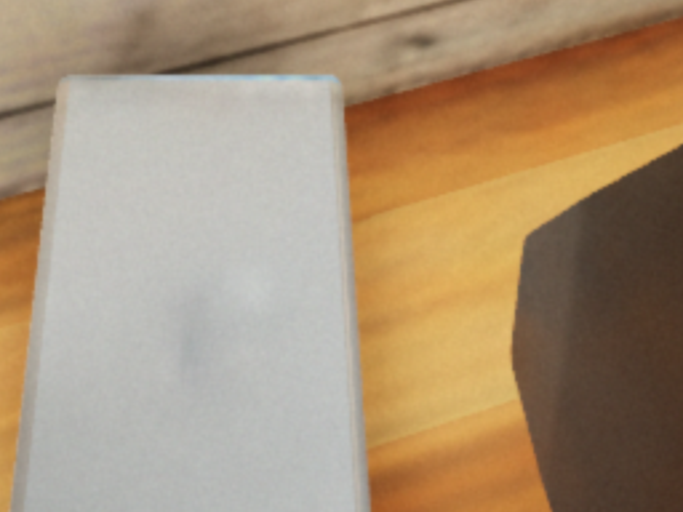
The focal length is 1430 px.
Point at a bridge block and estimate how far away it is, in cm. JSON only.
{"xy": [156, 302], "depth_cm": 12.9}
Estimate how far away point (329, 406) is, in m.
0.122
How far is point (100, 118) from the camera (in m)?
0.144
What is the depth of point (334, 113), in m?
0.144
